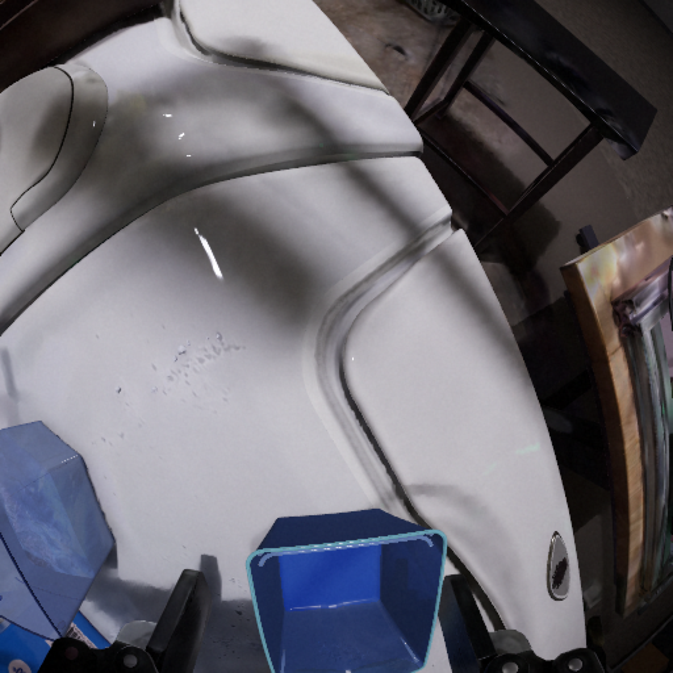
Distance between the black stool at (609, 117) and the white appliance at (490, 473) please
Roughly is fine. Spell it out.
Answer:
sixty-three centimetres
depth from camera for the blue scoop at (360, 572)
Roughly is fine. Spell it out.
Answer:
thirteen centimetres
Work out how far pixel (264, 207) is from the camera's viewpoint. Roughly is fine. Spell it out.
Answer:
fourteen centimetres
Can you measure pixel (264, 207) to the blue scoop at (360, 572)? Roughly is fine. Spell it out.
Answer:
seventeen centimetres
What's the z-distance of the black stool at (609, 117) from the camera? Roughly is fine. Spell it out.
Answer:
thirty-six centimetres
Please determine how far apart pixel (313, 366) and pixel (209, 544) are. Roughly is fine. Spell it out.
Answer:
ten centimetres
